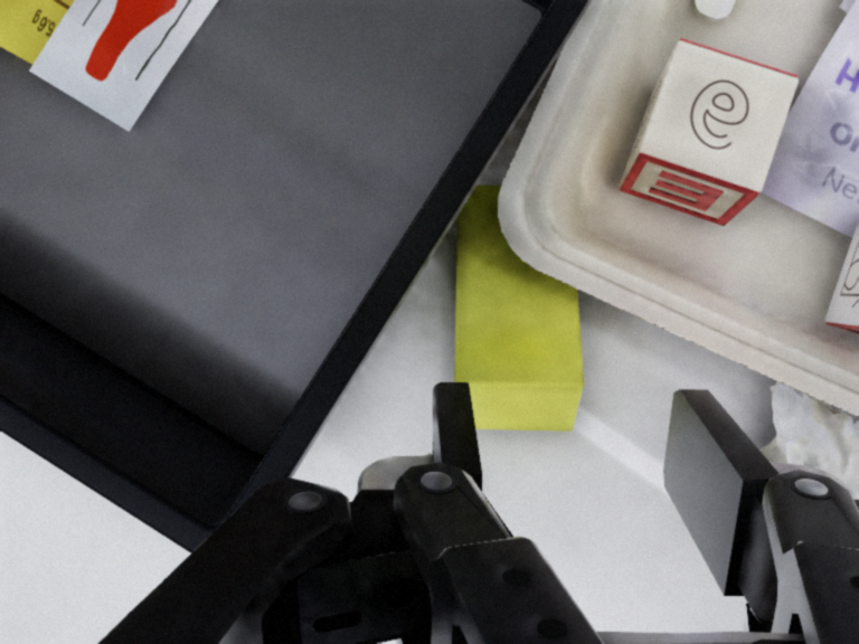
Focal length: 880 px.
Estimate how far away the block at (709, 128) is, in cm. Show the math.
True size ≈ 4.1 cm
Opposite edges: (682, 212), (735, 54)
Apparent size = √((735 − 682)² + (212 − 54)²) = 167 px
Distance from the camera = focal length × true size / apparent size = 880 × 4.1 / 167 = 21.6 cm
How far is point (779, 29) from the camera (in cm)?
23.5
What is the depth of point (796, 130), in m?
0.227
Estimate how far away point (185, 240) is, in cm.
23.4
